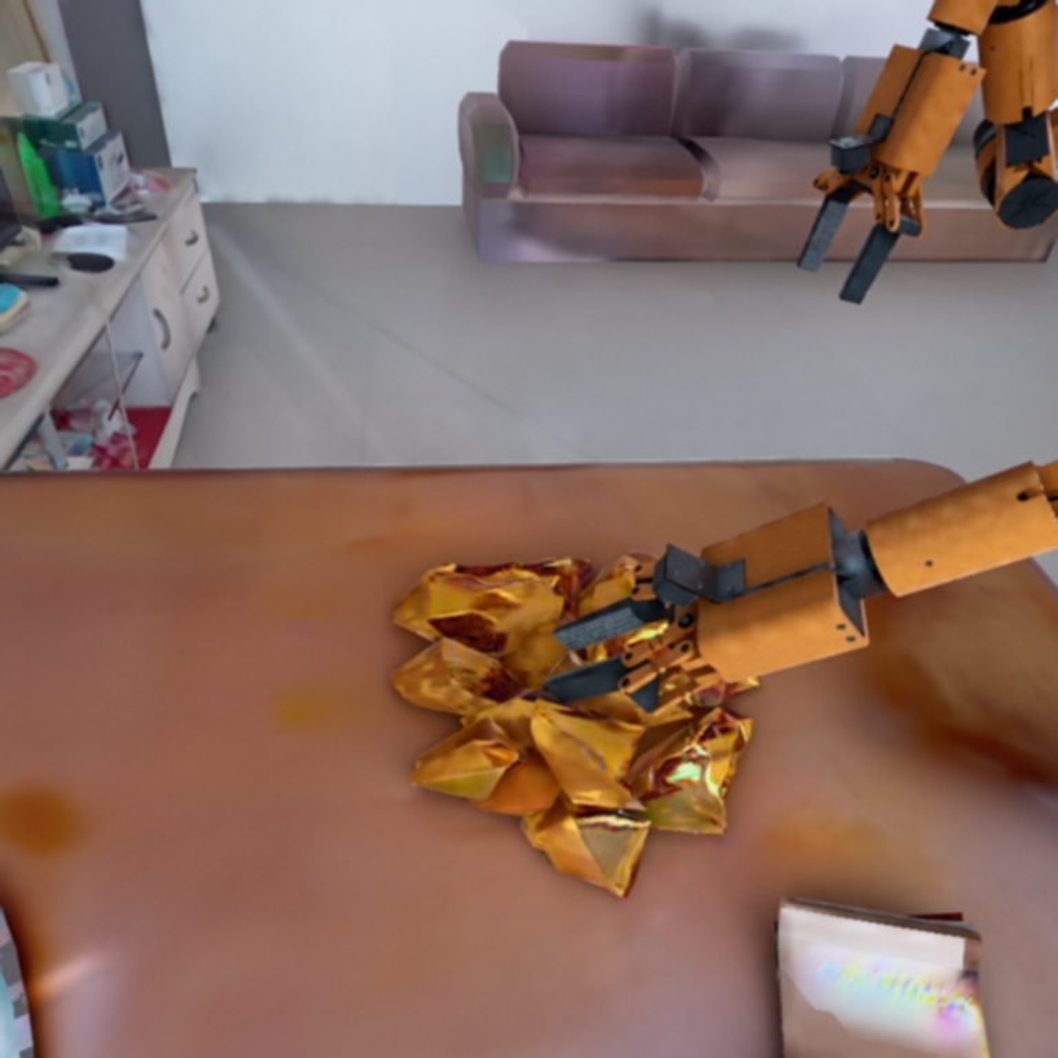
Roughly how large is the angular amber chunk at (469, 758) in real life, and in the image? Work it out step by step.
Actual span ≈ 5.5 cm
Opposite edges: (440, 790), (499, 728)
Span in the image = √((499 − 440)² + (790 − 728)²) = 86 px
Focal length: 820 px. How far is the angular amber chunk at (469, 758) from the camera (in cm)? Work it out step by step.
Distance = focal length × actual span / span in the image = 820 × 5.5 / 86 = 52.4 cm
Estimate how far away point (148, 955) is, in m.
0.45
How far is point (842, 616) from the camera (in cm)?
41.3
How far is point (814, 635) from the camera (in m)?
0.43
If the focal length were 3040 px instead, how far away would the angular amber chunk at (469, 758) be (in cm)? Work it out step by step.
Distance = focal length × actual span / span in the image = 3040 × 5.5 / 86 = 194.4 cm
